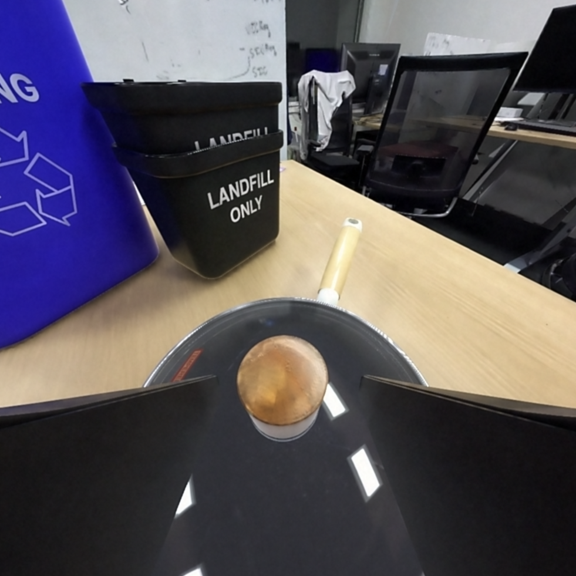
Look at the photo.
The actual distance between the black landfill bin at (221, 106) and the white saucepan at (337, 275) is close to nineteen centimetres.
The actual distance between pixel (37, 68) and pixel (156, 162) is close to twelve centimetres.
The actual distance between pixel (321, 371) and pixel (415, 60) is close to one hundred thirty-eight centimetres.
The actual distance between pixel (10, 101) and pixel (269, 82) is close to twenty-three centimetres.
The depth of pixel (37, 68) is nineteen centimetres.
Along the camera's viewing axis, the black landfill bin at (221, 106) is twenty-one centimetres out.
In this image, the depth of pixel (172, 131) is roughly nineteen centimetres.
